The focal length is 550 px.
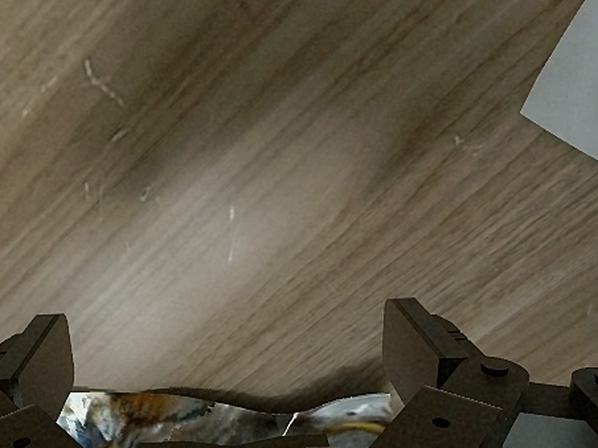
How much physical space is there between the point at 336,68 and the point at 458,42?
0.046 meters

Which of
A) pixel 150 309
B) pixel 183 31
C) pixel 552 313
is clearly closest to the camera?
pixel 183 31

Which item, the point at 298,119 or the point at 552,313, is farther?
the point at 552,313

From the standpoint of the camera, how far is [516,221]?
243mm

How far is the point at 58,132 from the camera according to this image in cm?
20.5

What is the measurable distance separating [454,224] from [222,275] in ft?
0.324

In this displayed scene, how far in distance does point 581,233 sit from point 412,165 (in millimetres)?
81

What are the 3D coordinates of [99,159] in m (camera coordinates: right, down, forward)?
(-0.078, -0.025, 0.210)

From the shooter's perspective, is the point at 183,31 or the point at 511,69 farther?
the point at 511,69

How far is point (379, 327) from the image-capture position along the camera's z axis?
0.805 ft

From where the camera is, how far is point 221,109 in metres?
0.213

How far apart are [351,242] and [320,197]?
2.4cm

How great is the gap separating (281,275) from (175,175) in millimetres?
61

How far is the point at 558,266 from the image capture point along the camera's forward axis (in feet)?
0.825

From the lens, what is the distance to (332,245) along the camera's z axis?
0.764 feet

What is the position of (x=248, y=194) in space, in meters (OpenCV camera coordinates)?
(-0.021, -0.011, 0.222)

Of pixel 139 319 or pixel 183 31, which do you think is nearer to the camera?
pixel 183 31

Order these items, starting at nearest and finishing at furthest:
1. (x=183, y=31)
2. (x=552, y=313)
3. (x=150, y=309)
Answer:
(x=183, y=31) → (x=150, y=309) → (x=552, y=313)

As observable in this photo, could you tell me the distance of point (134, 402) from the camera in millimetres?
231

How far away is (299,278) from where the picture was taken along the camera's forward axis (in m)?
0.234

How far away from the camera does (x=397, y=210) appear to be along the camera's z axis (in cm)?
23.4

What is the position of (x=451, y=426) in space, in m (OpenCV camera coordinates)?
(0.022, 0.030, 0.081)

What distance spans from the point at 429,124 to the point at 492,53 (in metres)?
0.034
